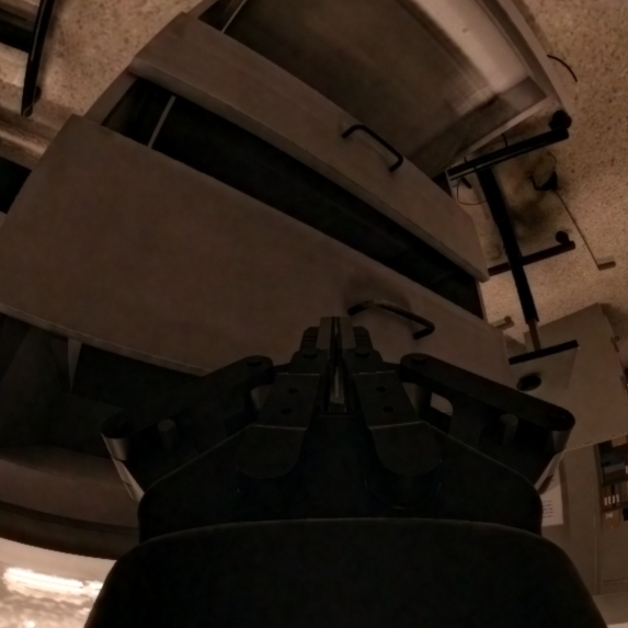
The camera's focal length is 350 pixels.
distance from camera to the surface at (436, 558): 0.9 in.
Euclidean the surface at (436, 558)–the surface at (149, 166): 10.2 in.
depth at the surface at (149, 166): 8.3 in.
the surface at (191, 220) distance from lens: 8.7 in.
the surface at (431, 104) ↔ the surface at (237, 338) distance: 26.0 in.
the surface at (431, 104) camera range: 23.8 in.
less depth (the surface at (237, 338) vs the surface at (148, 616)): The surface at (148, 616).
